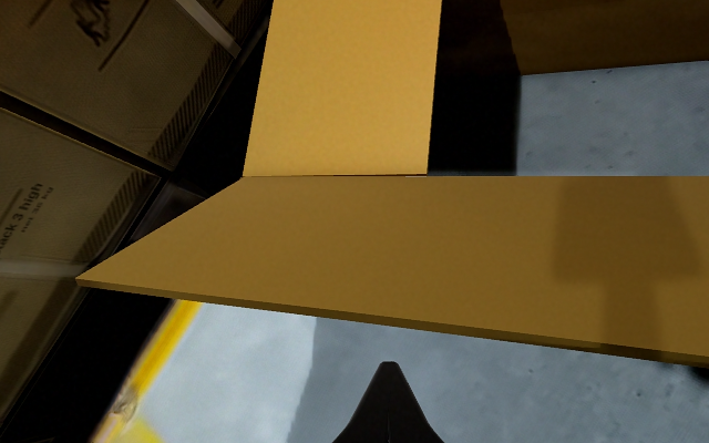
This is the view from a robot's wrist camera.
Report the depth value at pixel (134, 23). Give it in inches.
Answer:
approx. 16.8 inches
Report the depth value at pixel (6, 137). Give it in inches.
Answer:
approx. 15.4 inches
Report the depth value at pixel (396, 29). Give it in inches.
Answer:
approx. 11.4 inches
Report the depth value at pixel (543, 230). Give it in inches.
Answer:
approx. 6.8 inches
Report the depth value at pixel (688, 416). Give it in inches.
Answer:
approx. 17.1 inches
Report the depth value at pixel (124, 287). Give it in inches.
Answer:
approx. 7.0 inches
